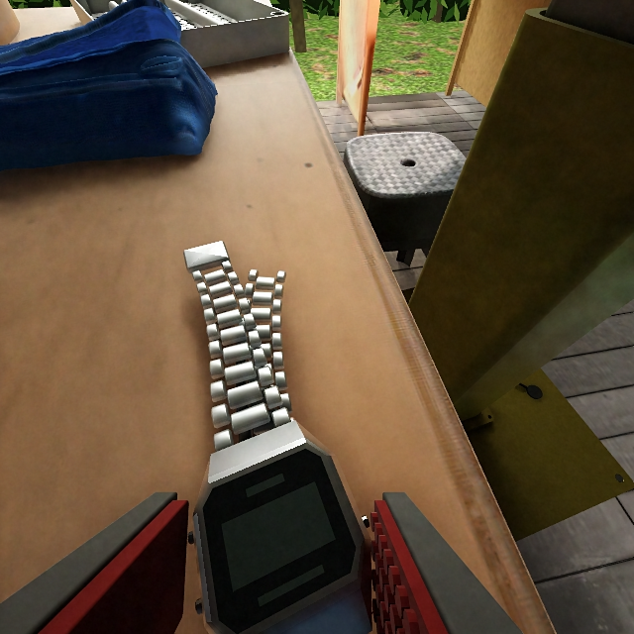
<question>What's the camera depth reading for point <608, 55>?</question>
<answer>About 15.5 centimetres from the camera.</answer>
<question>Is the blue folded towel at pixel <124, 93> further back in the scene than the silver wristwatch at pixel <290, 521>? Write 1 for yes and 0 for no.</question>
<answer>1</answer>
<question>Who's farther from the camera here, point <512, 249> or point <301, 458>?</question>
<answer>Point <512, 249> is further away.</answer>
